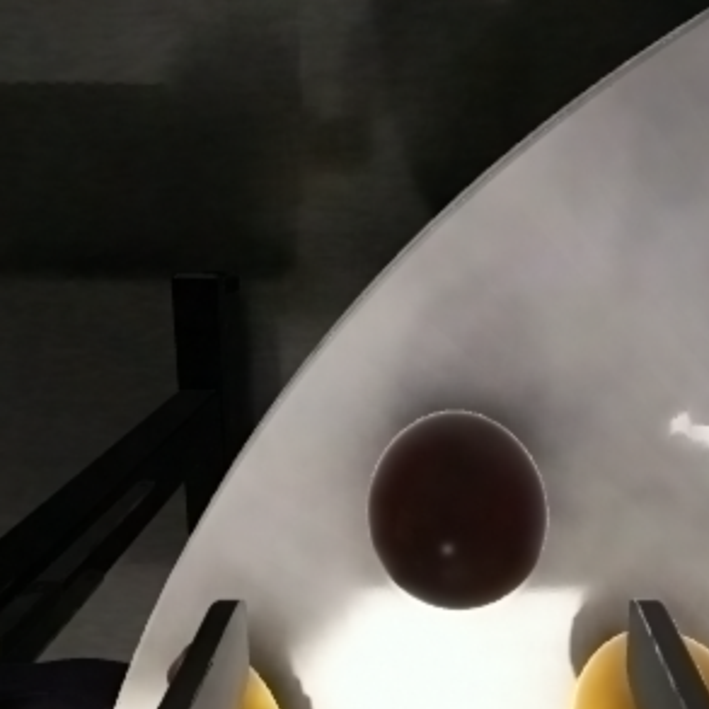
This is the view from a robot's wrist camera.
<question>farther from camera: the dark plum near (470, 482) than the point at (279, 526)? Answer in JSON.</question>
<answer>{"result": false}</answer>
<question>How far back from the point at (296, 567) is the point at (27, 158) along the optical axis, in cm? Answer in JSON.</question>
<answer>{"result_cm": 74.5}</answer>
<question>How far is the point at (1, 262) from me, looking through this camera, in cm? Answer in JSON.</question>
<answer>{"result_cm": 103.6}</answer>
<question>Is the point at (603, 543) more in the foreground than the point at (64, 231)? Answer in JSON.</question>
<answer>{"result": true}</answer>
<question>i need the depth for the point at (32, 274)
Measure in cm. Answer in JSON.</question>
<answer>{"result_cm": 103.5}</answer>
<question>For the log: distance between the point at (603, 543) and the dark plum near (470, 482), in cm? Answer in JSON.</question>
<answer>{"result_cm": 8.3}</answer>
